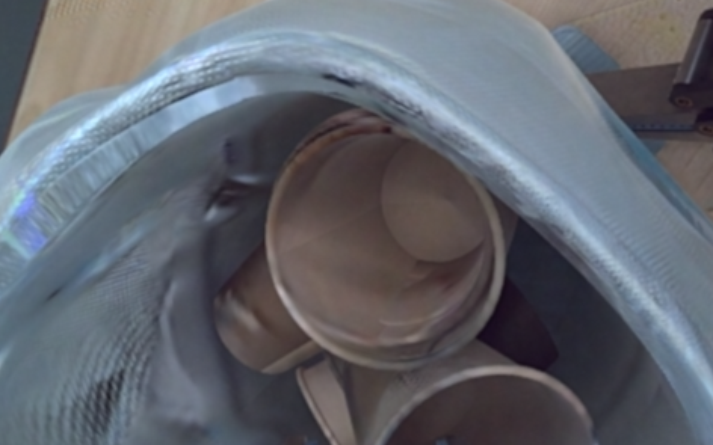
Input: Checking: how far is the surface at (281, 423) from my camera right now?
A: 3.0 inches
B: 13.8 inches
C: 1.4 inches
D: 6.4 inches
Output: B
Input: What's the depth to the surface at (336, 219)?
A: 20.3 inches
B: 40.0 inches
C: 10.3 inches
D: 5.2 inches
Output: C
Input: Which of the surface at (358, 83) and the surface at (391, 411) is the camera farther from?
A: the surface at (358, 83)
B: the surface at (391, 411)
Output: B
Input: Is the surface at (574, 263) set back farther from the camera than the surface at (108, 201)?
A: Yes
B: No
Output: B
